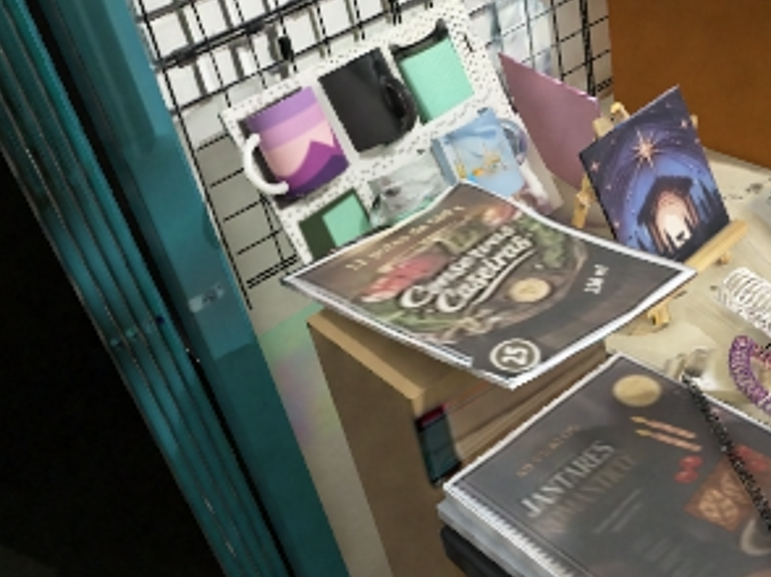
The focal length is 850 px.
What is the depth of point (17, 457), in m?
2.079
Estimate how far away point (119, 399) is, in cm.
215.4
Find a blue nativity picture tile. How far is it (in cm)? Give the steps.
Position in the image: (672, 174)
Endpoints: (626, 118), (687, 259)
Apparent size = sqrt((687 - 626)^2 + (259 - 118)^2) = 154 px
Real size: about 15.2 cm
Depth = focal length * real size / apparent size = 850 * 15.2 / 154 = 83.9 cm
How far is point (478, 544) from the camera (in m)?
0.667
